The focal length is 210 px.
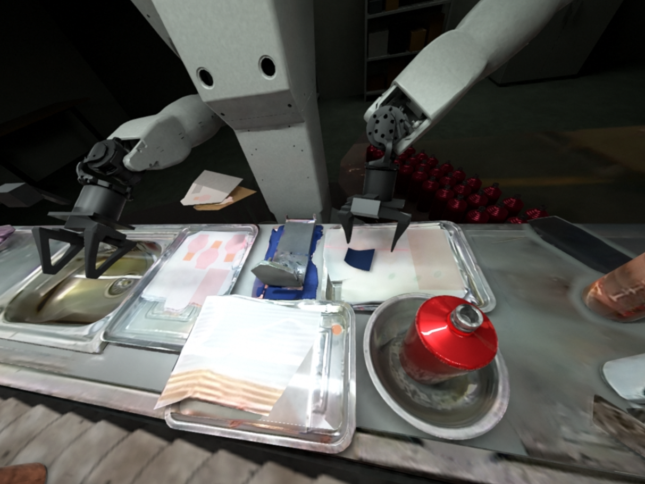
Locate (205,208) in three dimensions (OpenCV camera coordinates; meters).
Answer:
(-0.685, -0.192, 1.224)

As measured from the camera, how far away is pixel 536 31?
33.7 cm

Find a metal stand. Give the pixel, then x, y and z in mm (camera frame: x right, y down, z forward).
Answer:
(288, 250), at (-91, 27, 568)

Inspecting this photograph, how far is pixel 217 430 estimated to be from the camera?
11.76 inches

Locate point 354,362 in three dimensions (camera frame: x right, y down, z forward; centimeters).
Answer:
(5.2, 19.3, 32.6)

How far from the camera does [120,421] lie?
339mm

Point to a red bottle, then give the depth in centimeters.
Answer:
(453, 208), 96.7 centimeters

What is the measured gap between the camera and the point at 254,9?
303 millimetres

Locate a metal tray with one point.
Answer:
[162, 323]

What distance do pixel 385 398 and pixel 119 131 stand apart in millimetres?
693

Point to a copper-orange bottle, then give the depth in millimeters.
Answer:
(623, 286), 340 millimeters

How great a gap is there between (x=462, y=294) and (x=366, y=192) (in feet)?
0.955

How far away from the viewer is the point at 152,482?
0.286m

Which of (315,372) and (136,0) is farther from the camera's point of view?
(136,0)

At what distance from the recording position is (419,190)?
4.021ft

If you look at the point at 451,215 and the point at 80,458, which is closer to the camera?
the point at 80,458

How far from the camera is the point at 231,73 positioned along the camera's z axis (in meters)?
0.365

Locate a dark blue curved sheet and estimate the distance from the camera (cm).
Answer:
(354, 256), 51.6 cm

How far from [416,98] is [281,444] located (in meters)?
0.542

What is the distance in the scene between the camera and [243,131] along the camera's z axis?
1.647 feet

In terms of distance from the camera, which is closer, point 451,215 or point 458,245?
point 458,245

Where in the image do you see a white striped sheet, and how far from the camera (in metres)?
(224, 361), 0.358 metres

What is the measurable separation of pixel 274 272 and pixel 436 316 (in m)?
0.306
